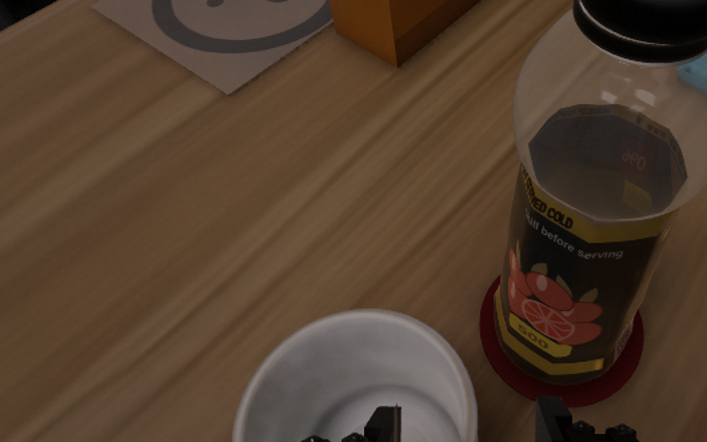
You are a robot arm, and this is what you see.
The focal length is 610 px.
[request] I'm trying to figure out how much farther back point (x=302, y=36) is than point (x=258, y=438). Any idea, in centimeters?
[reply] About 24.9 cm.
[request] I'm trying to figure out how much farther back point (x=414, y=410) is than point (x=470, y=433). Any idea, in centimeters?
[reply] About 9.6 cm.
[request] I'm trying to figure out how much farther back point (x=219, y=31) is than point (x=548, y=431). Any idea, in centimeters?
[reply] About 36.5 cm.
